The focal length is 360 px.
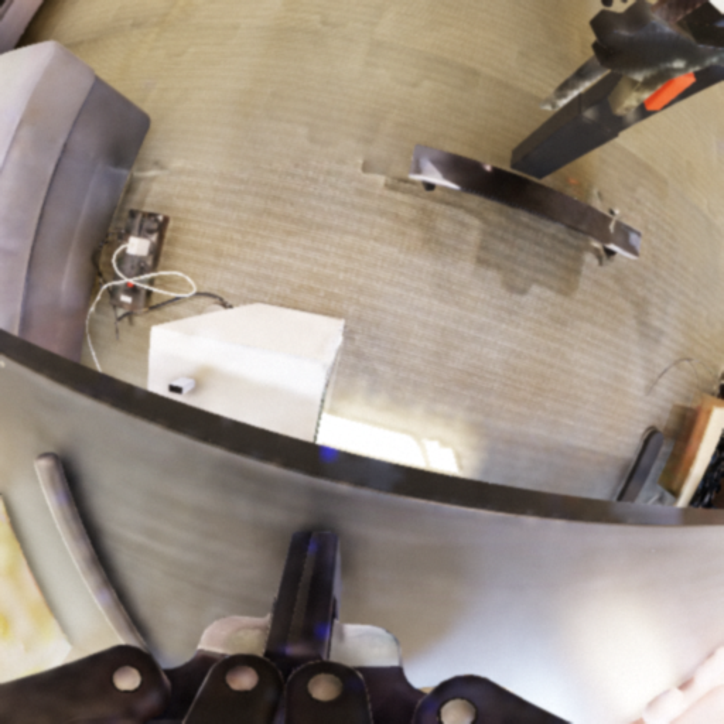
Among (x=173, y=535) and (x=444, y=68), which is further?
(x=444, y=68)

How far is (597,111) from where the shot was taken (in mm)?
339

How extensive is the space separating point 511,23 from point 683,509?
1187 millimetres

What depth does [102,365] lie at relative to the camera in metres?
0.81

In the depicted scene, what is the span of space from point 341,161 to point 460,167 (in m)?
0.27

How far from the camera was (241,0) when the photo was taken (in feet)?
1.98

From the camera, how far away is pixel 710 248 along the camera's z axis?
73.6cm

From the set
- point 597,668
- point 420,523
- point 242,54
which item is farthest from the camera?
point 242,54

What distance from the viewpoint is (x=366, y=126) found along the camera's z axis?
703mm

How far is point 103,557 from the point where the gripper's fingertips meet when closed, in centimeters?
7.9

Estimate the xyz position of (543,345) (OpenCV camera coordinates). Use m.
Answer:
(0.451, -0.040, 0.805)

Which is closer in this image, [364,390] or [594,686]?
[594,686]

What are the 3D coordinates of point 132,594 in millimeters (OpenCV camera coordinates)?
(-82, 83, 89)

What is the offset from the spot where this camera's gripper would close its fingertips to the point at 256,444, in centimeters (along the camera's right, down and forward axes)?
(-1.5, -3.0, 0.1)

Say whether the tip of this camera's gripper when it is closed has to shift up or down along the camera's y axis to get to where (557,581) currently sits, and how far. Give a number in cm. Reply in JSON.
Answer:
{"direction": "down", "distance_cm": 2.0}

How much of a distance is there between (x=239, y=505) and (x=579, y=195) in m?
0.99

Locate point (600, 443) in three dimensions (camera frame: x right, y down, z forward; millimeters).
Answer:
(697, 238, 861)

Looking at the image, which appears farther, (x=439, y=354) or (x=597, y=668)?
(x=439, y=354)

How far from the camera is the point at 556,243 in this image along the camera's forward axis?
29.69 inches

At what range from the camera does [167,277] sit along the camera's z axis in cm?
77.1

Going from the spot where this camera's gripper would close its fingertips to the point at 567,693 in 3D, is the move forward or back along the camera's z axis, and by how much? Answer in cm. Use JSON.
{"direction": "forward", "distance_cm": 2.7}

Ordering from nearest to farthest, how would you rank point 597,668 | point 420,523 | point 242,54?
point 420,523 → point 597,668 → point 242,54

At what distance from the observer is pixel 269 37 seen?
0.64 meters

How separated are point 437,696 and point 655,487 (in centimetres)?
140.3

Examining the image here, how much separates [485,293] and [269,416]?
1.991ft

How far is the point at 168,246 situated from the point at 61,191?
1.025 ft

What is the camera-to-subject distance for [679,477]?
2.631 ft
